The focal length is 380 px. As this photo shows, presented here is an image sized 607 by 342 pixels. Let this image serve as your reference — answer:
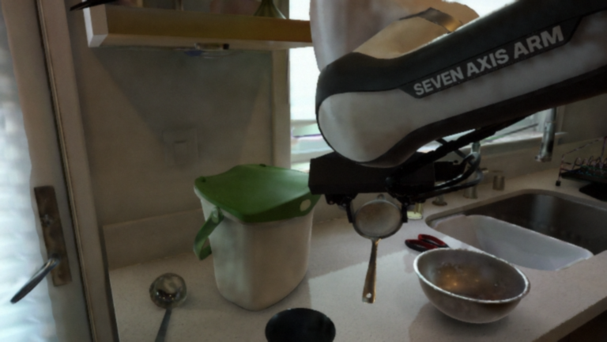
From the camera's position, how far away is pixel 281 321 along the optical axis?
1.496 ft

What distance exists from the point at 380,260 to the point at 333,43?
65.9cm

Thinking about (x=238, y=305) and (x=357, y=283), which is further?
(x=357, y=283)

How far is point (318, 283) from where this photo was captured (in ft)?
2.682

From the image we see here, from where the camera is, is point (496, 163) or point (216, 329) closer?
point (216, 329)

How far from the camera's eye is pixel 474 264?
0.789m

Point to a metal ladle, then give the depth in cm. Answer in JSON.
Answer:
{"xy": [169, 285], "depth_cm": 75.3}

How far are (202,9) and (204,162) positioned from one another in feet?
1.171

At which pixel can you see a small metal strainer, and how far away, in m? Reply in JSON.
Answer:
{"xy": [386, 221], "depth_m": 0.553}

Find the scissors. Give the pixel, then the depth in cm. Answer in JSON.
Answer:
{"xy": [422, 243], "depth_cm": 98.6}

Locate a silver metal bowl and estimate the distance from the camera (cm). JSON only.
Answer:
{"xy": [472, 289], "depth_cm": 77.2}

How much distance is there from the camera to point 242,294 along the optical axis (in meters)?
0.708

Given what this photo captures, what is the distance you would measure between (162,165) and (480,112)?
0.803m

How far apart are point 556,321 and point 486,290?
0.395ft

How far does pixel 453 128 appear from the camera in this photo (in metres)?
0.245

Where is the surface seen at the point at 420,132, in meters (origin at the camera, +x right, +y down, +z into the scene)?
(0.080, -0.026, 0.260)

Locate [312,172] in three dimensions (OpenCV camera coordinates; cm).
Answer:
(1.0, 0.2, 42.7)

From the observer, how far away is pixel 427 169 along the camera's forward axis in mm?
393

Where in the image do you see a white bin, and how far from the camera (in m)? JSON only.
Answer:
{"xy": [264, 241], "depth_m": 0.665}

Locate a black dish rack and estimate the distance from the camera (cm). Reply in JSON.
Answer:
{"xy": [593, 181], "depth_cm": 140.3}

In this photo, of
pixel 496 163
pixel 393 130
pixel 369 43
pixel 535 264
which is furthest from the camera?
pixel 496 163

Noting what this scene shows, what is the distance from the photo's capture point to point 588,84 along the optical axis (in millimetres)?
187

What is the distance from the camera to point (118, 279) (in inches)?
32.93
